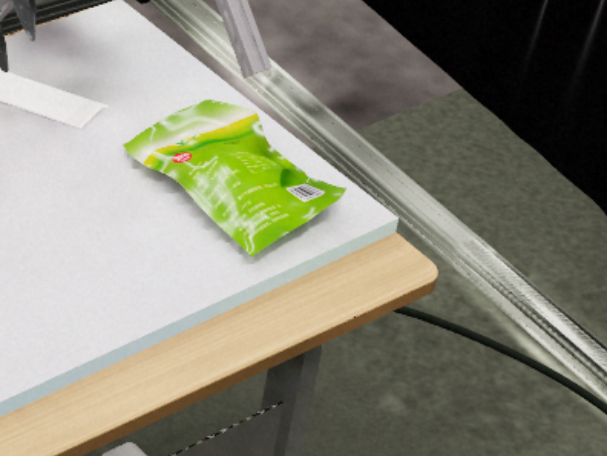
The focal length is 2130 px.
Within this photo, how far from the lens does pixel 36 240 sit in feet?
7.175

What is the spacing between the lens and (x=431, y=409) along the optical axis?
9.968 feet

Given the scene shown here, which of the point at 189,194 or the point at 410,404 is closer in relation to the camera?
the point at 189,194

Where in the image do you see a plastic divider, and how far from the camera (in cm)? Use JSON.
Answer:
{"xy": [14, 89], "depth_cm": 238.0}

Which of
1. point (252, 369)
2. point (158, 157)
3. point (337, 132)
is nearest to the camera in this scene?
point (252, 369)

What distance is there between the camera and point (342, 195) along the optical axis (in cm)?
227.1

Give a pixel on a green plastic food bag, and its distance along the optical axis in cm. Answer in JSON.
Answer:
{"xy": [241, 157], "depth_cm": 228.8}

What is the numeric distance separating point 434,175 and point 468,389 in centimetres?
50.4

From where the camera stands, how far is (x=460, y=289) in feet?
10.686

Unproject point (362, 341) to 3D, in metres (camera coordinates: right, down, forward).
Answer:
(0.087, 0.166, 3.129)

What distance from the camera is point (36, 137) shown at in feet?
7.620

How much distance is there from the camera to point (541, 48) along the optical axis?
11.457ft

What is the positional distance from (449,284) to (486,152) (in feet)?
1.188

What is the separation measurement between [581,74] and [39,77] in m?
1.270

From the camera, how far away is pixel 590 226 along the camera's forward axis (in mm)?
3429

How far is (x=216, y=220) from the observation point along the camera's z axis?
7.307ft

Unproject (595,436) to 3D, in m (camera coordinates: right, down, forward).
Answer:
(0.415, 0.297, 3.045)

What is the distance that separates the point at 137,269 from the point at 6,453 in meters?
0.284

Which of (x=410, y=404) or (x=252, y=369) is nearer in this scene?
(x=252, y=369)
